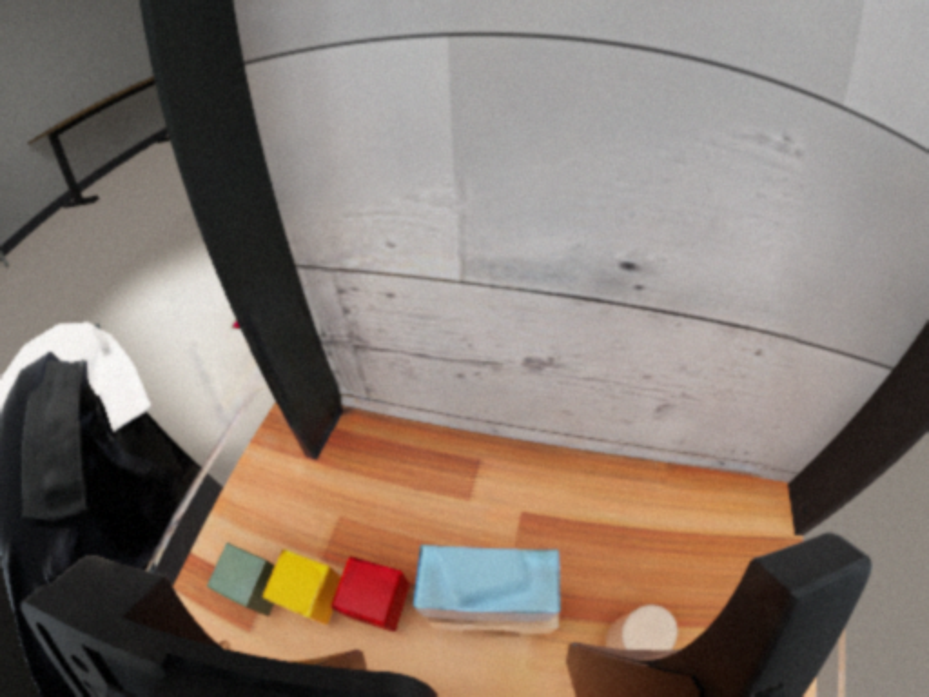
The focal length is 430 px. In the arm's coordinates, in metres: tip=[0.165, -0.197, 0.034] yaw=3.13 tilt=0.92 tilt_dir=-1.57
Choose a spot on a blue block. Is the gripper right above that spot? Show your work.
Blue block: at (532, 594)
Where the gripper would land: (469, 664)
Gap right in the picture ≈ 0.028 m
Gap up in the picture ≈ 0.027 m
Picture right, in the arm's axes = (cos(yaw), sin(yaw)) = (cos(3.13), sin(3.13)) = (-1.000, 0.012)
Picture up, in the arm's axes = (-sin(yaw), cos(yaw)) = (-0.012, -1.000)
Move = gap right × picture right + gap up × picture up = 0.028 × (-1.000, 0.012) + 0.027 × (-0.012, -1.000) = (-0.028, -0.027) m
New position = tip + move = (0.165, -0.197) + (-0.028, -0.027) = (0.137, -0.224) m
Length of the move = √((-0.028)² + (-0.027)²) = 0.039 m
Lined up (within 0.02 m)? 0.039 ≥ 0.02, so no
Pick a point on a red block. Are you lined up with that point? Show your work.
Red block: at (369, 590)
Where the gripper would land: (469, 664)
Gap right in the picture ≈ -0.046 m
Gap up in the picture ≈ 0.036 m
Picture right, in the arm's axes = (cos(yaw), sin(yaw)) = (cos(3.13), sin(3.13)) = (-1.000, 0.012)
Picture up, in the arm's axes = (-sin(yaw), cos(yaw)) = (-0.012, -1.000)
Move = gap right × picture right + gap up × picture up = -0.046 × (-1.000, 0.012) + 0.036 × (-0.012, -1.000) = (0.046, -0.037) m
New position = tip + move = (0.165, -0.197) + (0.046, -0.037) = (0.211, -0.234) m
Length of the move = √(0.046² + (-0.037)²) = 0.059 m
Lined up (within 0.02 m)? 0.059 ≥ 0.02, so no
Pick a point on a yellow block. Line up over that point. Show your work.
Yellow block: at (307, 589)
Where the gripper would land: (469, 664)
Gap right in the picture ≈ -0.078 m
Gap up in the picture ≈ 0.035 m
Picture right, in the arm's axes = (cos(yaw), sin(yaw)) = (cos(3.13), sin(3.13)) = (-1.000, 0.012)
Picture up, in the arm's axes = (-sin(yaw), cos(yaw)) = (-0.012, -1.000)
Move = gap right × picture right + gap up × picture up = -0.078 × (-1.000, 0.012) + 0.035 × (-0.012, -1.000) = (0.078, -0.036) m
New position = tip + move = (0.165, -0.197) + (0.078, -0.036) = (0.243, -0.233) m
Length of the move = √(0.078² + (-0.036)²) = 0.086 m
Lined up before the move (within 0.02 m)? 0.086 ≥ 0.02, so no
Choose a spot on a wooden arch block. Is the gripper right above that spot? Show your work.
Wooden arch block: at (547, 625)
Where the gripper would land: (469, 664)
Gap right in the picture ≈ 0.037 m
Gap up in the picture ≈ 0.016 m
Picture right, in the arm's axes = (cos(yaw), sin(yaw)) = (cos(3.13), sin(3.13)) = (-1.000, 0.012)
Picture up, in the arm's axes = (-sin(yaw), cos(yaw)) = (-0.012, -1.000)
Move = gap right × picture right + gap up × picture up = 0.037 × (-1.000, 0.012) + 0.016 × (-0.012, -1.000) = (-0.037, -0.016) m
New position = tip + move = (0.165, -0.197) + (-0.037, -0.016) = (0.128, -0.213) m
Length of the move = √((-0.037)² + (-0.016)²) = 0.040 m
Lined up (within 0.02 m)? 0.040 ≥ 0.02, so no
